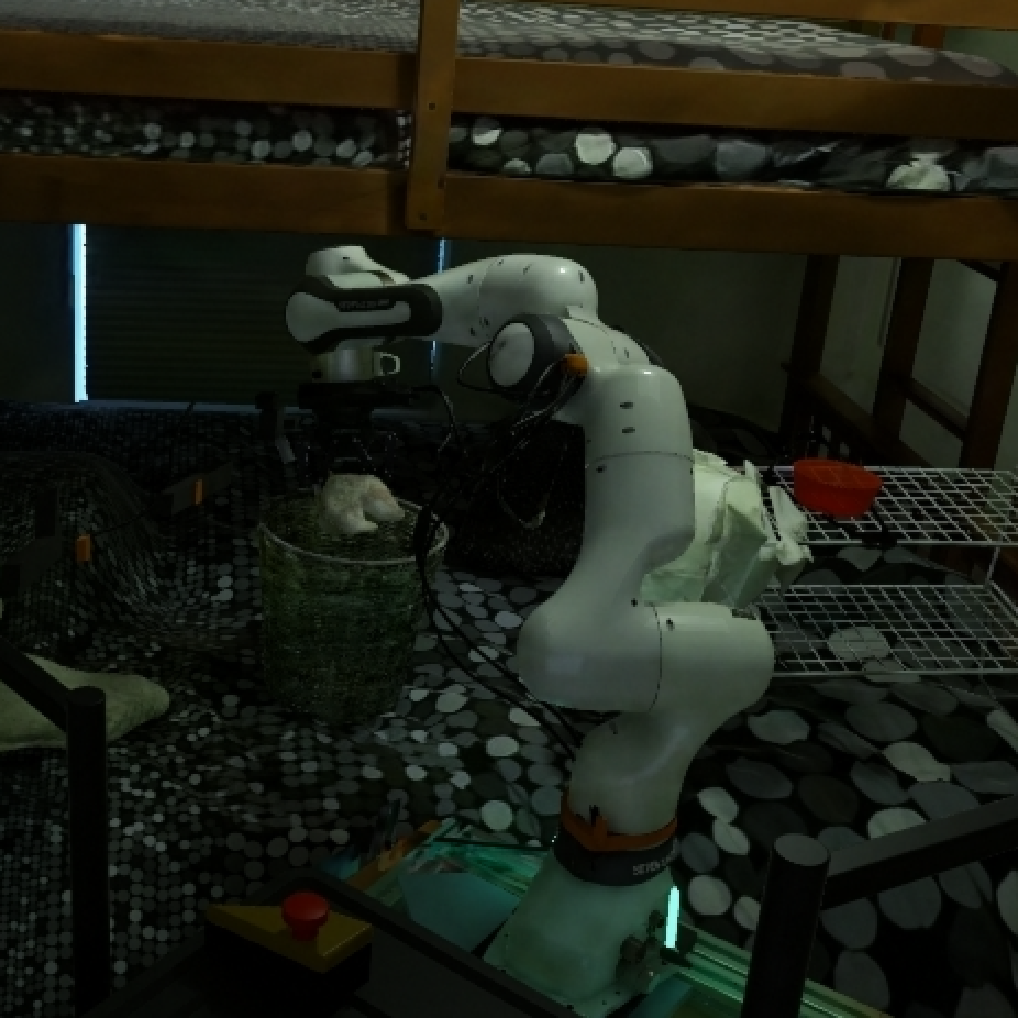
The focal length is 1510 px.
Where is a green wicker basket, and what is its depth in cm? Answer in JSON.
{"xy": [379, 691], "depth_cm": 210.1}
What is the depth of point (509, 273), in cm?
168.5
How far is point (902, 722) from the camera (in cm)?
217.1
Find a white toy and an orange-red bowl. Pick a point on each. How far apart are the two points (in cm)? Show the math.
White toy: pixel (370, 502), depth ≈ 200.6 cm
Orange-red bowl: pixel (838, 478), depth ≈ 207.1 cm
Difference in the image plane ≈ 64.2 cm
Depth difference = 207.1 − 200.6 = 6.5 cm
Total distance = √(difference in the image plane² + depth difference²) = √(64.2² + 6.5²) = 64.5 cm
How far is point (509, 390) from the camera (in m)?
1.58
